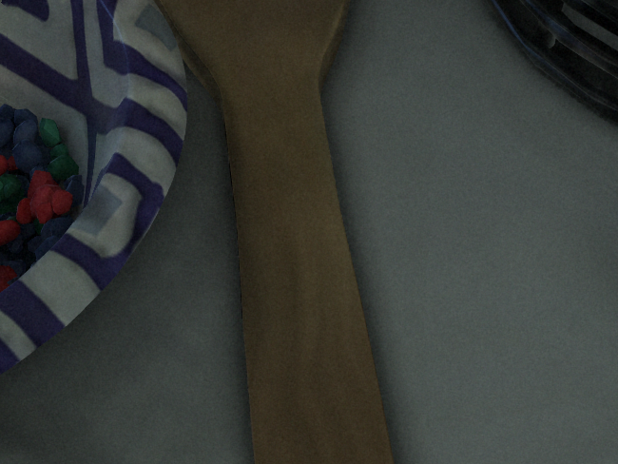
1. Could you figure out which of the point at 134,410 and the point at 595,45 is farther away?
The point at 595,45, I'd say.
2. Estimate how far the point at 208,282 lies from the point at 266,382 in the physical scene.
Approximately 32 millimeters.
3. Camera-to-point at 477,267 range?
It's roughly 242 millimeters from the lens.
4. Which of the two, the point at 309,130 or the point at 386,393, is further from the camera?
The point at 309,130 is deeper.
